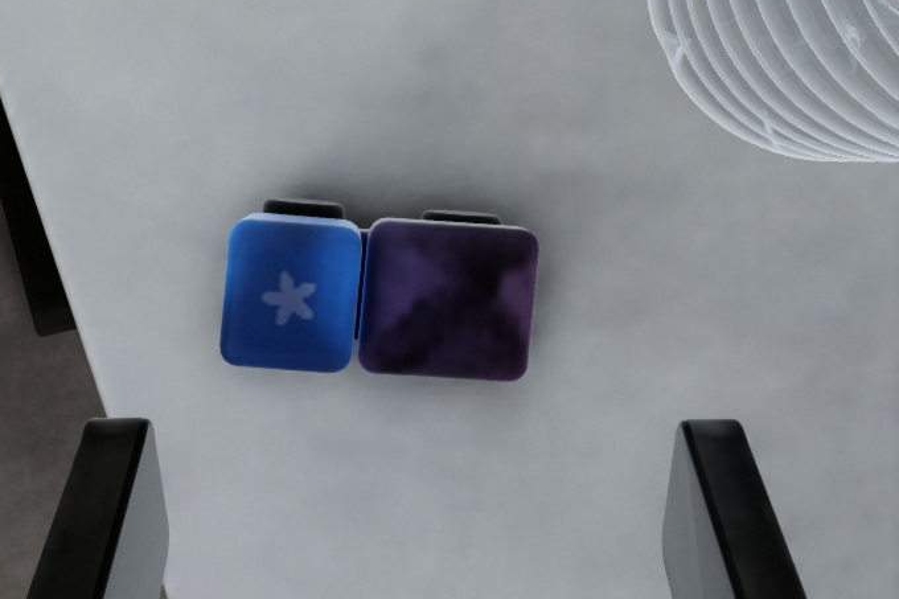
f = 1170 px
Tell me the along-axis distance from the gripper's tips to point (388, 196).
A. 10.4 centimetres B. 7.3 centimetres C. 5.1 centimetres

B

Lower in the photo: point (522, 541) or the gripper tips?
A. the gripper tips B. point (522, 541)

B

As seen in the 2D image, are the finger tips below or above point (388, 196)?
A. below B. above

A

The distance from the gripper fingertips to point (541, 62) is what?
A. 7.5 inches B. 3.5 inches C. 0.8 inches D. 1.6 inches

B

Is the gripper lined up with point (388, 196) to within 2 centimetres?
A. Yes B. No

A

